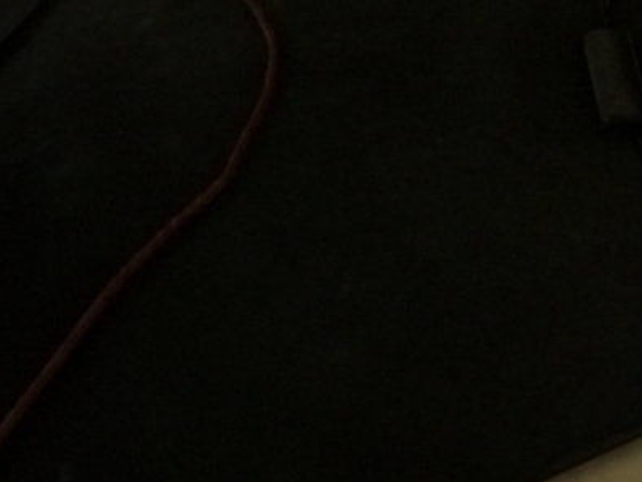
1. The keyboard cable at (45, 0) and the spot at pixel (20, 328): which is further from the camera?
the keyboard cable at (45, 0)
2. Find the depth of the mouse cable at (161, 238).
roughly 405 mm
3. What is the distance between the camera and the spot at pixel (454, 169)?
roughly 402 mm
4. Which sits closer to the camera, the spot at pixel (338, 320) or the spot at pixel (171, 79), in this frame?
the spot at pixel (338, 320)
5. Can you tell me which is farther away, the spot at pixel (310, 182) or the spot at pixel (583, 256)?
the spot at pixel (310, 182)
6. Measure the mouse cable at (161, 238) to the spot at pixel (171, 79), straight line.
roughly 109 mm
7. What's the range from the camera to the spot at pixel (72, 168)?
roughly 452 mm
